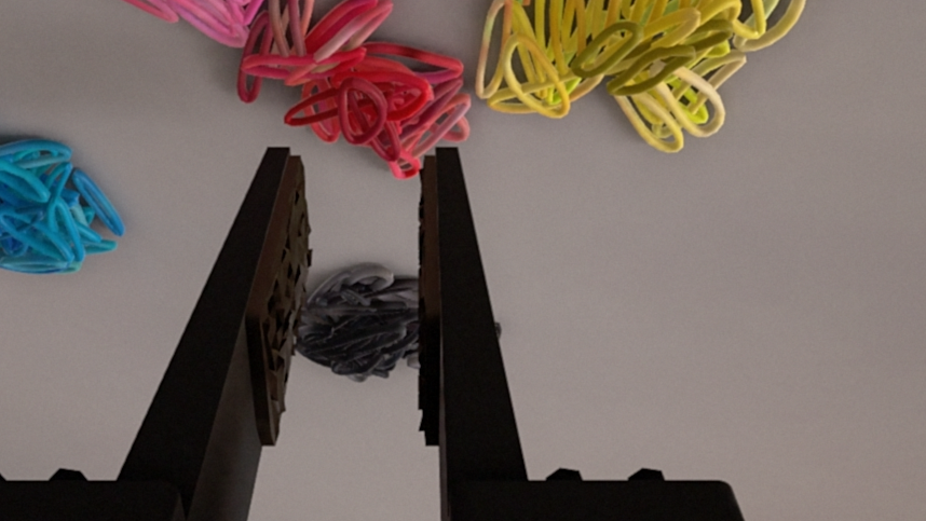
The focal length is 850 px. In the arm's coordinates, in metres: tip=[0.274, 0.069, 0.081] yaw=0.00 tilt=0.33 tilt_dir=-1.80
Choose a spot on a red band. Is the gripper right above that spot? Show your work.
Red band: pixel (380, 119)
Going straight down, the gripper lands at: (381, 102)
Offset right in the image ≈ 0.000 m
Offset up in the image ≈ -0.005 m
Image right, in the arm's axes = (cos(yaw), sin(yaw)) = (cos(0.00), sin(0.00)) = (1.000, 0.000)
Image up, in the arm's axes = (-sin(yaw), cos(yaw)) = (0.000, 1.000)
Move = offset right * image right + offset up * image up = 0.000 * (1.000, 0.000) + (-0.005) * (0.000, 1.000) = (0.000, -0.005) m
Target = tip + move = (0.274, 0.069) + (0.000, -0.005) = (0.274, 0.064) m
Distance to move = sqrt(0.000^2 + (-0.005)^2) = 0.005 m
Lined up (within 0.02 m)? 0.005 < 0.02, so yes
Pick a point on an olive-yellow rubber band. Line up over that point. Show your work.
Olive-yellow rubber band: pixel (637, 39)
Going straight down, the gripper lands at: (381, 102)
Offset right in the image ≈ 0.048 m
Offset up in the image ≈ 0.023 m
Image right, in the arm's axes = (cos(yaw), sin(yaw)) = (cos(0.00), sin(0.00)) = (1.000, 0.000)
Image up, in the arm's axes = (-sin(yaw), cos(yaw)) = (0.000, 1.000)
Move = offset right * image right + offset up * image up = 0.048 * (1.000, 0.000) + 0.023 * (0.000, 1.000) = (0.048, 0.023) m
Target = tip + move = (0.274, 0.069) + (0.048, 0.023) = (0.322, 0.092) m
Distance to move = sqrt(0.048^2 + 0.023^2) = 0.053 m
Lined up to begin with (within 0.02 m)? 0.053 >= 0.02, so no
